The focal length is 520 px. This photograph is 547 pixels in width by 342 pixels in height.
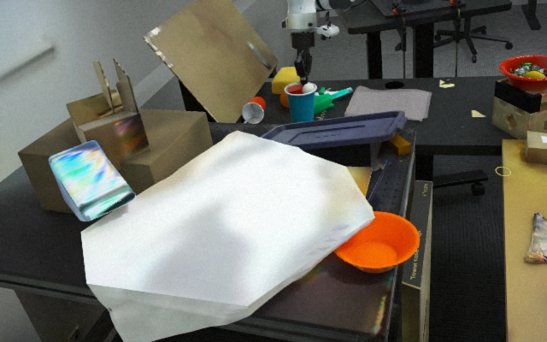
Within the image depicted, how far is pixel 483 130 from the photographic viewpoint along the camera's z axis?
1507 millimetres

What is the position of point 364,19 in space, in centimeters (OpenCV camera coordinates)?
(34.9, -58.1, 198.8)

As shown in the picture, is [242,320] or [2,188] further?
[2,188]

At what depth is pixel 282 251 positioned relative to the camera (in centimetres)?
89.7

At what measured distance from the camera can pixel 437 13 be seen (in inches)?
75.55

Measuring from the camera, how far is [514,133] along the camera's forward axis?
1.442 m

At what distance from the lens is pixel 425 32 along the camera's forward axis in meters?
2.012

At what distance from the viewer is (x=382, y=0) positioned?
2132 mm

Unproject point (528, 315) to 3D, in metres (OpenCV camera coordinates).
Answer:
(0.443, 0.250, 0.901)

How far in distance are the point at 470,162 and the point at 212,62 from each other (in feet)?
5.256

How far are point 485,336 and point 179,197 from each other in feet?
4.310

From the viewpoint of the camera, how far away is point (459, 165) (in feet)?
8.901

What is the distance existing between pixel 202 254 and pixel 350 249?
30.1 centimetres

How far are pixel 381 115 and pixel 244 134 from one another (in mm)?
427

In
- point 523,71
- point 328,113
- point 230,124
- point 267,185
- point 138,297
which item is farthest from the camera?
point 328,113

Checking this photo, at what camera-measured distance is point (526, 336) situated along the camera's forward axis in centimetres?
86.4

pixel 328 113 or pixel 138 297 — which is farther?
pixel 328 113
